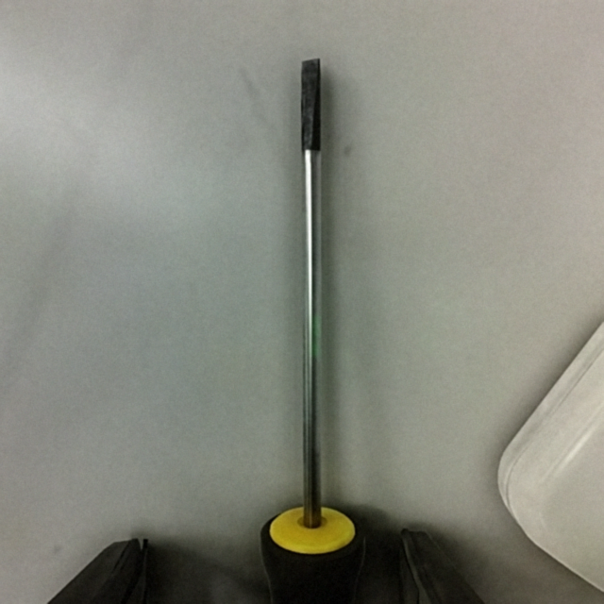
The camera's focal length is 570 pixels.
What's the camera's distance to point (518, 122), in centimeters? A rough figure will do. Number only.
9
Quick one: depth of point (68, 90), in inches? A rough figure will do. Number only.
4
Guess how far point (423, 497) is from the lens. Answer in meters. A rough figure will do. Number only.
0.11
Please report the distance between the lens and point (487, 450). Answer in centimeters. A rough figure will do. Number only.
10
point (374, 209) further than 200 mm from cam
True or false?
false
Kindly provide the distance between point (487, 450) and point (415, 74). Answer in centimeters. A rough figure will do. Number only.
7
